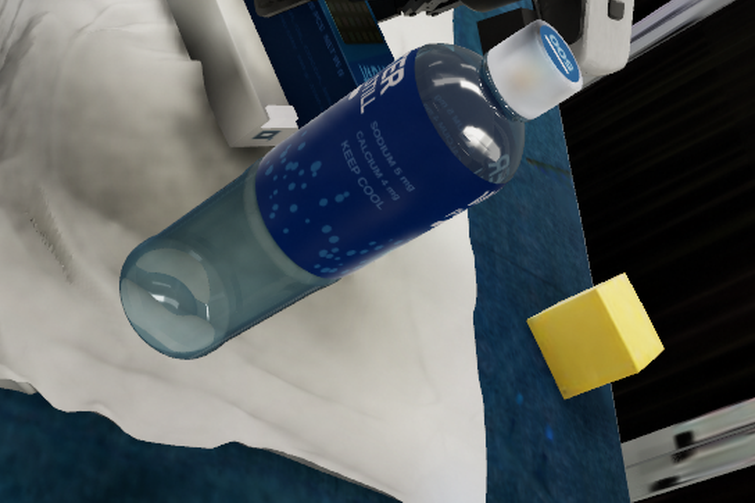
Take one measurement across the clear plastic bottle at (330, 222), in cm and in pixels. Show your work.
True size ≈ 6.3 cm
Endpoints: (280, 142), (360, 269)
Size in the image = √((360 - 280)² + (269 - 142)²) = 150 px
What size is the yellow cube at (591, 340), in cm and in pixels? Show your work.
True size ≈ 9.4 cm
Endpoints: (546, 362), (646, 314)
Size in the image = √((646 - 546)² + (362 - 314)²) = 111 px
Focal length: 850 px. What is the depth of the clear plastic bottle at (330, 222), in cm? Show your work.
Depth = focal length · true size / size in the image = 850 · 6.3 / 150 = 35.7 cm
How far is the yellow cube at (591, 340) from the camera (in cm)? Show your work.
Depth = focal length · true size / size in the image = 850 · 9.4 / 111 = 72.0 cm
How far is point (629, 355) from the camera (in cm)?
65.3
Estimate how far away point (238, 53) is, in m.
0.503
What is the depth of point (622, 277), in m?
0.712
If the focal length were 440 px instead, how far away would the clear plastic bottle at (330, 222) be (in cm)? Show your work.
Depth = focal length · true size / size in the image = 440 · 6.3 / 150 = 18.5 cm
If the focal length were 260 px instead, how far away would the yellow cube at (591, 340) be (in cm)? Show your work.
Depth = focal length · true size / size in the image = 260 · 9.4 / 111 = 22.0 cm
